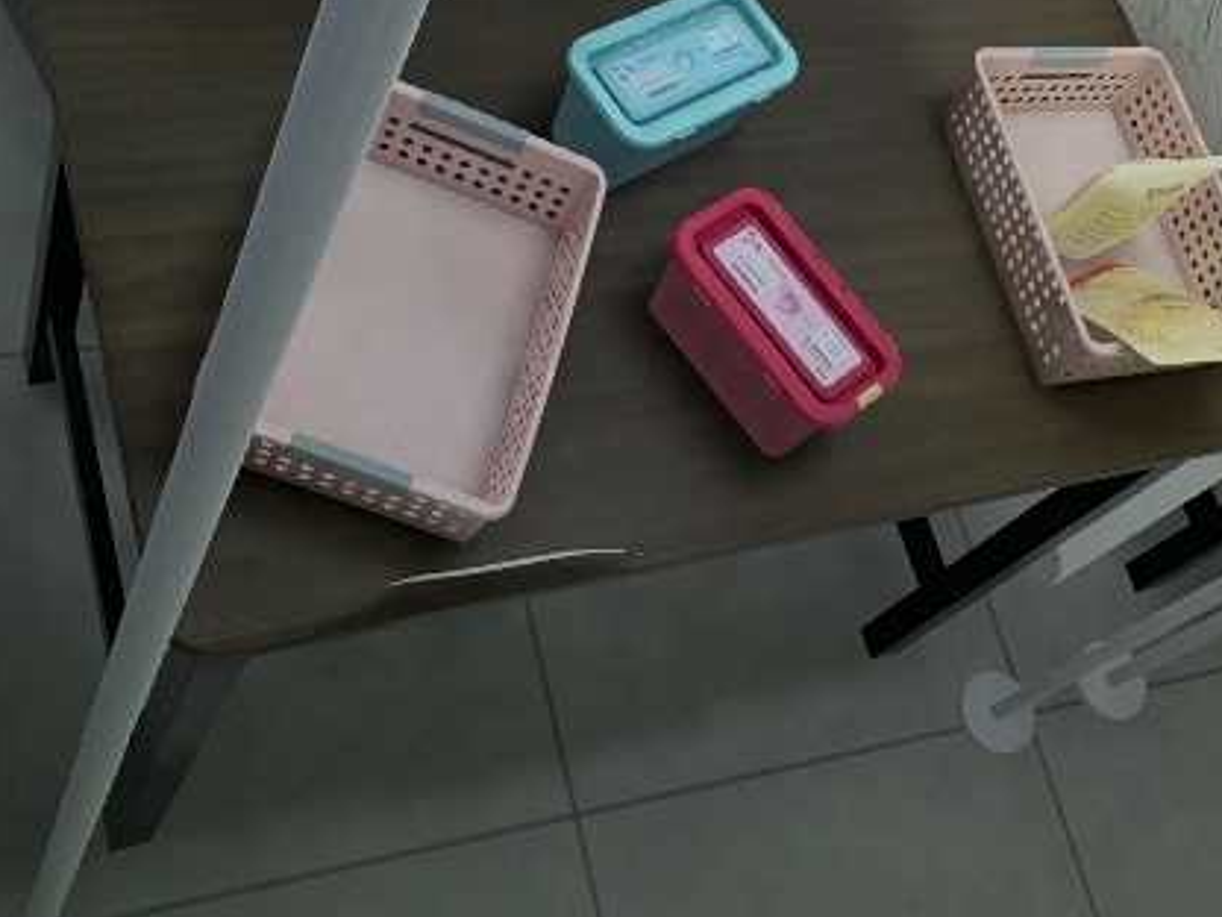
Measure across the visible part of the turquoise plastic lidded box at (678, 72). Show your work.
Physical span ~ 19.6 cm
Edge pixels: (552, 134), (775, 26)
Span in the image = sqrt((775 - 552)**2 + (134 - 26)**2) = 248 px
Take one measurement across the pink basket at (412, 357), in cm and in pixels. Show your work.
Physical span ~ 28.9 cm
Edge pixels: (367, 508), (518, 129)
Span in the image = sqrt((518 - 367)**2 + (508 - 129)**2) = 408 px
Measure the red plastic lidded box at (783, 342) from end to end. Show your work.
Physical span ~ 18.3 cm
Edge pixels: (686, 220), (845, 420)
Span in the image = sqrt((845 - 686)**2 + (420 - 220)**2) = 256 px
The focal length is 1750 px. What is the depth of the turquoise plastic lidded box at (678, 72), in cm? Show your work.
Depth = focal length * physical span / span in the image = 1750 * 19.6 / 248 = 138.3 cm
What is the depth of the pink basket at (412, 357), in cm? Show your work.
Depth = focal length * physical span / span in the image = 1750 * 28.9 / 408 = 124.0 cm
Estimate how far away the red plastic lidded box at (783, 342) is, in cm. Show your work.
Depth = focal length * physical span / span in the image = 1750 * 18.3 / 256 = 125.1 cm
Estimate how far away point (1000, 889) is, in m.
2.036
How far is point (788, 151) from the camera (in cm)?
147.1
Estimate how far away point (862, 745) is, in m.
2.057
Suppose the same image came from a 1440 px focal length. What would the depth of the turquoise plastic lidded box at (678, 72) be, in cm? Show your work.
Depth = focal length * physical span / span in the image = 1440 * 19.6 / 248 = 113.8 cm
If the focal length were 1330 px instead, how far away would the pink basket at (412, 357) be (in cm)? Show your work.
Depth = focal length * physical span / span in the image = 1330 * 28.9 / 408 = 94.2 cm
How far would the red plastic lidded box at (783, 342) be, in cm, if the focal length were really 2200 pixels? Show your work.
Depth = focal length * physical span / span in the image = 2200 * 18.3 / 256 = 157.3 cm
